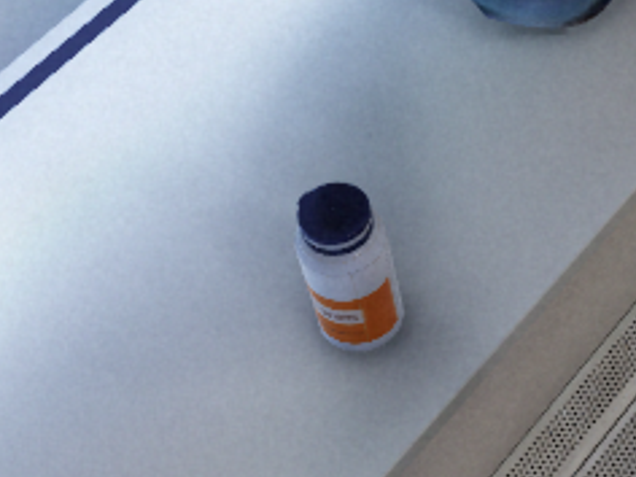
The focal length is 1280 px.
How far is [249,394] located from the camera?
74.4 centimetres

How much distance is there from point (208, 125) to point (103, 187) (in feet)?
0.28

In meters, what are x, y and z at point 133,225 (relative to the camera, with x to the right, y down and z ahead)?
(-0.121, -0.009, 0.836)

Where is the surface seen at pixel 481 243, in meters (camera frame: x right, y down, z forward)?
(0.099, 0.003, 0.781)

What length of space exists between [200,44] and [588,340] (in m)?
0.35

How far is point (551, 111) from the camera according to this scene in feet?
2.74

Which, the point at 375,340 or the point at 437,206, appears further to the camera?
the point at 437,206

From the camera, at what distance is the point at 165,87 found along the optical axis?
0.91m

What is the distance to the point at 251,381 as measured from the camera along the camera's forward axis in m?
0.75

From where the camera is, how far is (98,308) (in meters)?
0.80

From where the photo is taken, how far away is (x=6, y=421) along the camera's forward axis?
761 mm

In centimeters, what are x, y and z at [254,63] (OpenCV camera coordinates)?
(-4.5, -12.4, 90.6)

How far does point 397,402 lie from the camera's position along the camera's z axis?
72.5 centimetres

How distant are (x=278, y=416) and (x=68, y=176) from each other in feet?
0.82

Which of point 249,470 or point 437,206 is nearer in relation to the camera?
point 249,470

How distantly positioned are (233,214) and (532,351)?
8.33 inches

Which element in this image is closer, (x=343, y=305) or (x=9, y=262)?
(x=343, y=305)

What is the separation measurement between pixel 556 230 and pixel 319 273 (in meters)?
0.17

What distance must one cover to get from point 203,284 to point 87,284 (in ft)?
0.25

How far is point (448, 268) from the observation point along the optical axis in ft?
2.54

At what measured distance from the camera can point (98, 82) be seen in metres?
0.92
